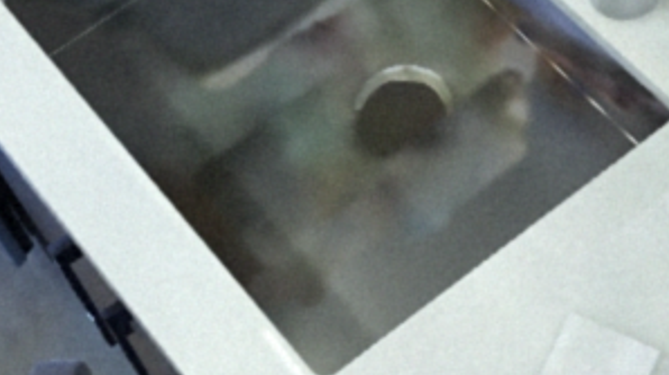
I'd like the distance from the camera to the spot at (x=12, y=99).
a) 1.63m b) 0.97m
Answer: a)
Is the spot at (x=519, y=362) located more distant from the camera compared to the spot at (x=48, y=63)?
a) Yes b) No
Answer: b)
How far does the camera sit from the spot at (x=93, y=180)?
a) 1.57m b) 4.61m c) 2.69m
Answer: a)
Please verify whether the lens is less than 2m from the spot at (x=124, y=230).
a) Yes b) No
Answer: a)
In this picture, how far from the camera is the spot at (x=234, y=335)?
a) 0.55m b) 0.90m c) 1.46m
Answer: c)
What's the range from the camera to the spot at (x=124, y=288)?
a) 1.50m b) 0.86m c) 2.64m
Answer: a)
